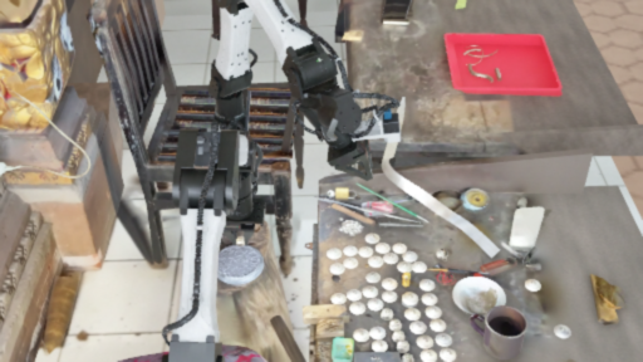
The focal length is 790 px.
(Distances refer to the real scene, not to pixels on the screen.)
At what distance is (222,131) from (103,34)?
3.088ft

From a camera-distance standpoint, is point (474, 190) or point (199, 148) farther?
point (474, 190)

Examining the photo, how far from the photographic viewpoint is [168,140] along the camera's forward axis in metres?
2.427

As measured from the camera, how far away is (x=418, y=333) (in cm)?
135.7

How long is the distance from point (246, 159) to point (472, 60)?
818 millimetres

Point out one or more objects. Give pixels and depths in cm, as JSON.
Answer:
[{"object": "wooden block", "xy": [334, 327], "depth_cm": 135.2}, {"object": "long silver strip", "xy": [430, 201], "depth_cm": 156.0}, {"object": "red plastic tray", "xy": [487, 74], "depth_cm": 193.5}]

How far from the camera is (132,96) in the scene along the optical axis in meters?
2.202

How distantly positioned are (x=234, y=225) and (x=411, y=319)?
0.395m

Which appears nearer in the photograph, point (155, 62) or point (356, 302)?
point (356, 302)

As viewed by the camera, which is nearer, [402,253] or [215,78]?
[402,253]

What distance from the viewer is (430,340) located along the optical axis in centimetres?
134.3

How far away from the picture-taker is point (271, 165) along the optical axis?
2288 mm

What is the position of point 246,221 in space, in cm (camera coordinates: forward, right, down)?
(153.2, -14.5, 7.9)

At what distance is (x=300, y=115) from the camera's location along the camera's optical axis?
8.705 ft

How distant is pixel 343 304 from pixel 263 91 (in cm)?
131.4

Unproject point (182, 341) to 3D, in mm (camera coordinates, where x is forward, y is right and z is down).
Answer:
(1136, -200, 230)

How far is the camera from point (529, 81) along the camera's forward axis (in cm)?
191.1

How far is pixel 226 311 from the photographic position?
1.717 m
